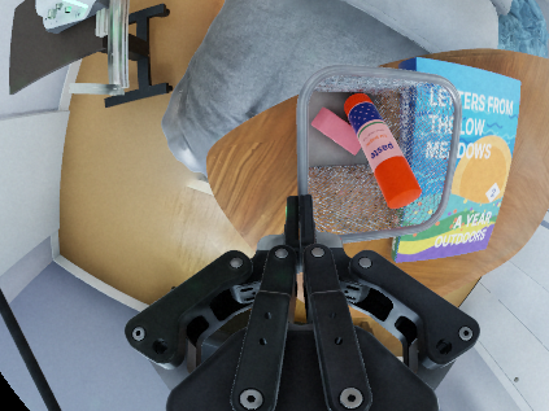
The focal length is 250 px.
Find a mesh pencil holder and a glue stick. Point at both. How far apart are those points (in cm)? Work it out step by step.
Mesh pencil holder: at (326, 95), depth ≈ 22.7 cm
Glue stick: at (383, 157), depth ≈ 17.3 cm
Offset across the image ≈ 7.2 cm
Depth offset = 22.7 − 17.3 = 5.4 cm
Total distance = √(offset across the image² + depth offset²) = √(7.2² + 5.4²) = 9.0 cm
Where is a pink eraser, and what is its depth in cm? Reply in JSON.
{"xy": [323, 123], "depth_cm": 22.6}
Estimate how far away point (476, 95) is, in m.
0.209
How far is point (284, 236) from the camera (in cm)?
11.1
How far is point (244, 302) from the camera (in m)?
0.095
